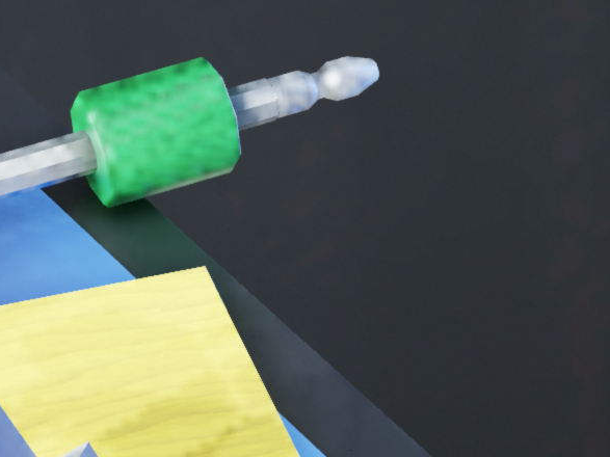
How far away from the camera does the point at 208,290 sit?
66.6cm

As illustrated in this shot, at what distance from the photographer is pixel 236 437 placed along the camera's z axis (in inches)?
24.70

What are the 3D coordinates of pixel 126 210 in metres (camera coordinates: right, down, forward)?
(-0.030, -0.003, 0.701)

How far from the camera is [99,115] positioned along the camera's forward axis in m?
0.692

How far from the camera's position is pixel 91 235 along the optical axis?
695mm

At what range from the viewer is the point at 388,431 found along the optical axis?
0.636 m

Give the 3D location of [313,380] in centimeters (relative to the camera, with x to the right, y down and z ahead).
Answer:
(0.1, 2.4, 65.0)

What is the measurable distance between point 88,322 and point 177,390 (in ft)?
0.086

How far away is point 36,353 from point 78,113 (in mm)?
62

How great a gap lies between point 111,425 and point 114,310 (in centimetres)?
3.4

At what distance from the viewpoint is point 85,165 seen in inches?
27.42

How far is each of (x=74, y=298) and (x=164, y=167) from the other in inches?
1.52

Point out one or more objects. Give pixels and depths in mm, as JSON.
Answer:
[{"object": "green-handled rod", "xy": [114, 121], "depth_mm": 692}]

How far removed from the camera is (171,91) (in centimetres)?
69.5

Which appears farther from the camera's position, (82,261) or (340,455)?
(82,261)

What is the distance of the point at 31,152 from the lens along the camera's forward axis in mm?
694

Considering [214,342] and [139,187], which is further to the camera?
[139,187]

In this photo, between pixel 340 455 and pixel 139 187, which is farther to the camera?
pixel 139 187
